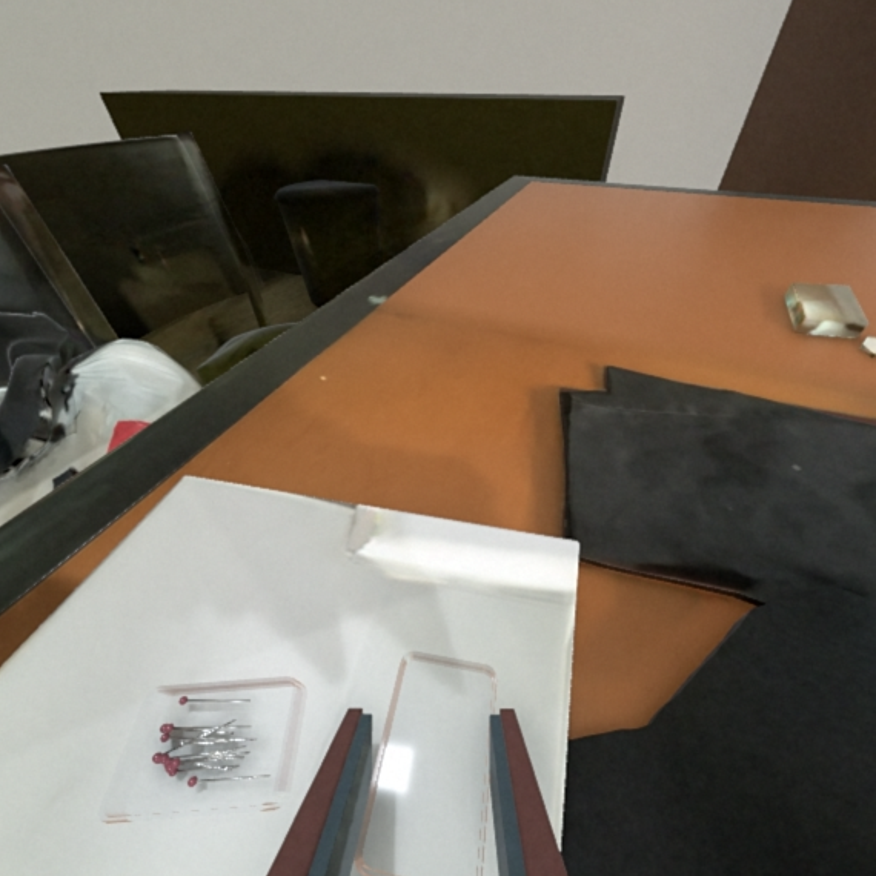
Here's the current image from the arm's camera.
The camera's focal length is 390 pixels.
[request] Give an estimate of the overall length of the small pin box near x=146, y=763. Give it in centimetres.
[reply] 5.2 centimetres.
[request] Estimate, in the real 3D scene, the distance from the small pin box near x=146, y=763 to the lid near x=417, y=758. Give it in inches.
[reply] 3.5 inches.
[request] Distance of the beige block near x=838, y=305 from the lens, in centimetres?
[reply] 45.1 centimetres.
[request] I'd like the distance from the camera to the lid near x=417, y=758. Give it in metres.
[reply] 0.114 metres.
